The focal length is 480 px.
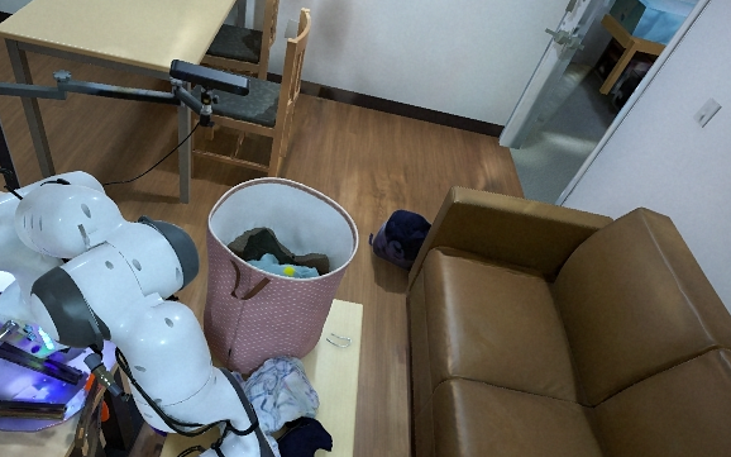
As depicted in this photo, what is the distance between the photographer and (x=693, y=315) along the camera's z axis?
1511 mm

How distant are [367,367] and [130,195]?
4.706 ft

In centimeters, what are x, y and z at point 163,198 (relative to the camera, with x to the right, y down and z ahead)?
(-103.0, -15.5, 240.7)

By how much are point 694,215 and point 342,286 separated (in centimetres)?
142.1

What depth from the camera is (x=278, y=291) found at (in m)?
1.166

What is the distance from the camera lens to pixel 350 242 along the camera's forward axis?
51.87 inches

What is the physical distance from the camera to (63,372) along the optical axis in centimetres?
100.0

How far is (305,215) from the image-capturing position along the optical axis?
1431 mm

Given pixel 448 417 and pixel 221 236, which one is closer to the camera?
pixel 221 236

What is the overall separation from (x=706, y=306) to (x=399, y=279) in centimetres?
125.0

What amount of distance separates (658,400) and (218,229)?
137.4 centimetres

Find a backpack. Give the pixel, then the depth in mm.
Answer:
(404, 234), 2162 mm

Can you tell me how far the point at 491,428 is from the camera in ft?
4.927

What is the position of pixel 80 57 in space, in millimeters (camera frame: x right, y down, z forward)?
(-1148, -686, 1858)

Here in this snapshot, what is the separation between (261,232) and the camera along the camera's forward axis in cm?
149.5

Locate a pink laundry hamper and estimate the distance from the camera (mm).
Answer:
[280, 323], 1258 mm

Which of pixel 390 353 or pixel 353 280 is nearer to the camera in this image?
pixel 390 353

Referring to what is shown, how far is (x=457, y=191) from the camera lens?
1895 millimetres

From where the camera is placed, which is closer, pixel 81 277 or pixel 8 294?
pixel 81 277
